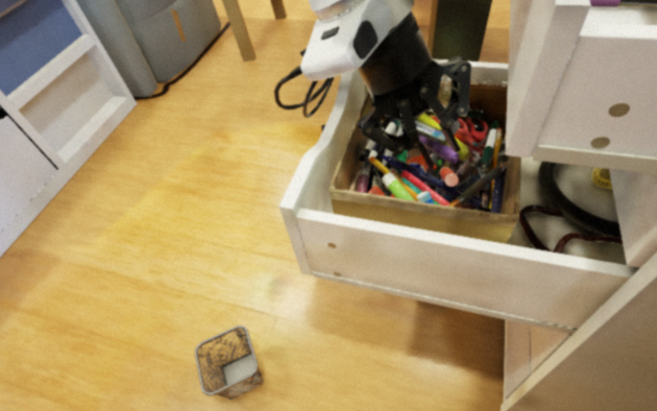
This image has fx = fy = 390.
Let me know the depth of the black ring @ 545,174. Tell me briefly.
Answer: Maybe 54.2 centimetres.
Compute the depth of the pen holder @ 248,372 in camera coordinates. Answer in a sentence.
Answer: The pen holder @ 248,372 sits about 76.3 centimetres away.
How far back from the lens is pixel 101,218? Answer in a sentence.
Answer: It's 106.8 centimetres away.
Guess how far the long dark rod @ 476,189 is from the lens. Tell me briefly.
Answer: 46.4 centimetres or so.
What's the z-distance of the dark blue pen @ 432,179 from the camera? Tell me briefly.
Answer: 48.8 centimetres.
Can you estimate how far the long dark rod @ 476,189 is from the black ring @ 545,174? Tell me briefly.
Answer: Somewhere around 15.1 centimetres.
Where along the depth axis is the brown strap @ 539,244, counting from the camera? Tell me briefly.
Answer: 47.8 centimetres or so.
